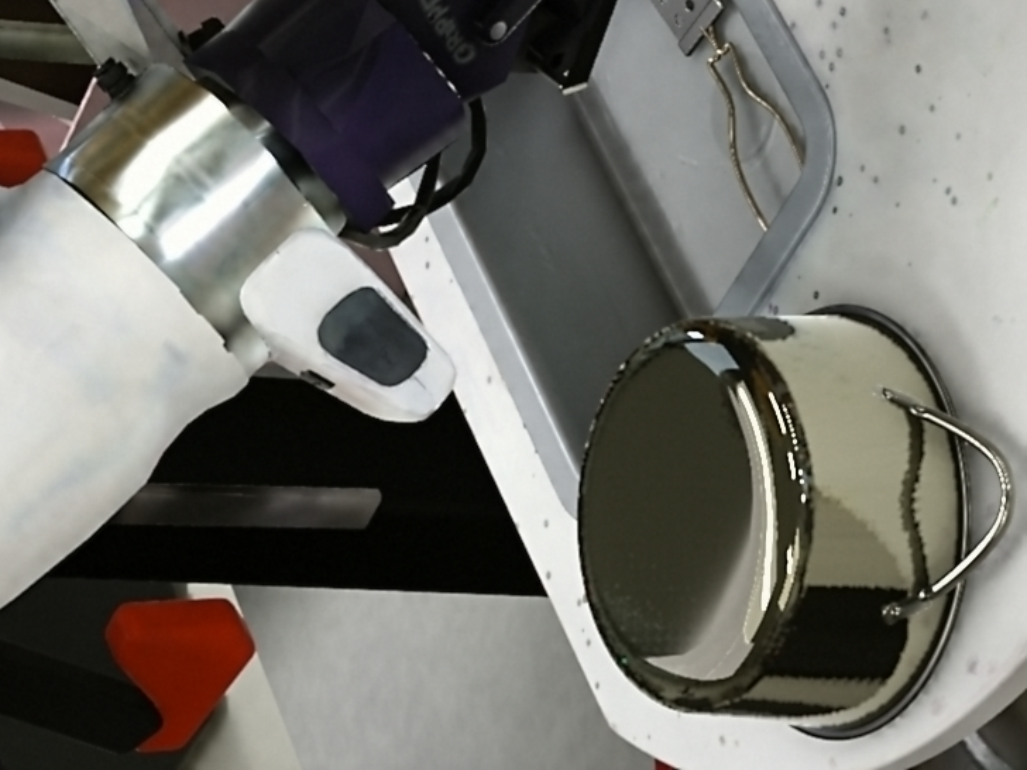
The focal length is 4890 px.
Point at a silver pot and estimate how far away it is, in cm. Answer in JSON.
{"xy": [759, 480], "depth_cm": 141.3}
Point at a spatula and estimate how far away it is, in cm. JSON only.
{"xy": [703, 23], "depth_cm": 167.3}
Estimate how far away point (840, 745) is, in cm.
147.2
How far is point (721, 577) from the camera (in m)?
1.43
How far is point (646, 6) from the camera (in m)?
1.71
